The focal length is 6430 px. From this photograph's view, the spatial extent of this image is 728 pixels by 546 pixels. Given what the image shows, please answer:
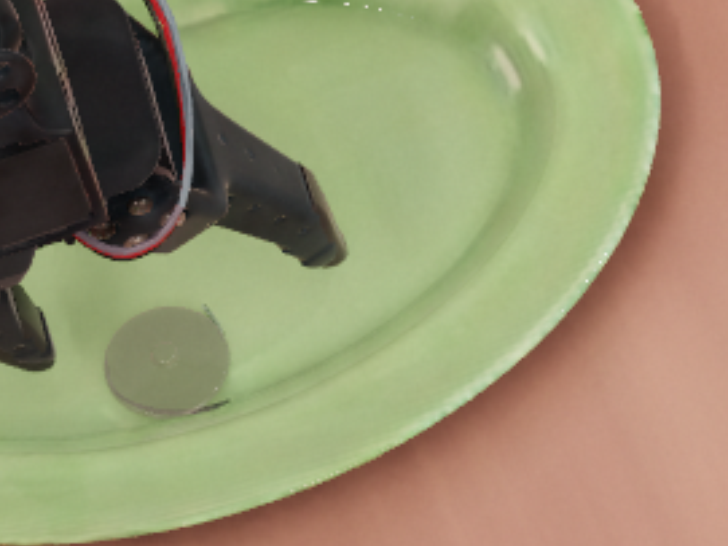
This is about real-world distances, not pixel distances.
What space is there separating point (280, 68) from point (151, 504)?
4.58 inches

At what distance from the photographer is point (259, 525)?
54.34 inches

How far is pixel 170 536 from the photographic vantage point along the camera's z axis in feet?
4.531

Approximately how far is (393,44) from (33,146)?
0.694 feet

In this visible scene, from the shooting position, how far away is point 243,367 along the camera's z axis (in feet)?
4.576

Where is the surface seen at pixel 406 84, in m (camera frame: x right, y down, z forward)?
(0.009, -0.042, 1.425)

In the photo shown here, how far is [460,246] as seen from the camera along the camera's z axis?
140.4cm

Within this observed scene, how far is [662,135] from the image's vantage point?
1.418 meters

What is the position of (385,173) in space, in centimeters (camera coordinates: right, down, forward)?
(0.5, -2.2, 141.5)

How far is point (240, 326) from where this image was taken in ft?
4.592

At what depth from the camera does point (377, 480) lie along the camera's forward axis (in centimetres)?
138.3

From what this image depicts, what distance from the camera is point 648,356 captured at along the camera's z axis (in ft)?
4.564
